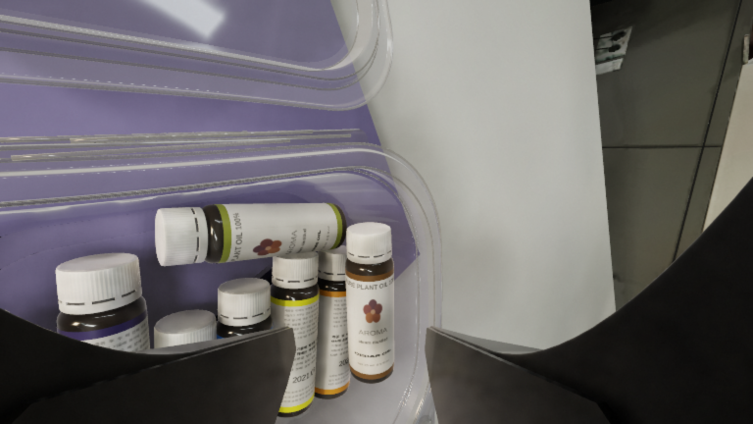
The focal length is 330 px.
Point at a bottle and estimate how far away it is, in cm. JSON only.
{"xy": [362, 320], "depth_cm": 15.7}
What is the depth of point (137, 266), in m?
0.12
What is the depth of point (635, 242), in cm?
120.6
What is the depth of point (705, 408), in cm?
2.2
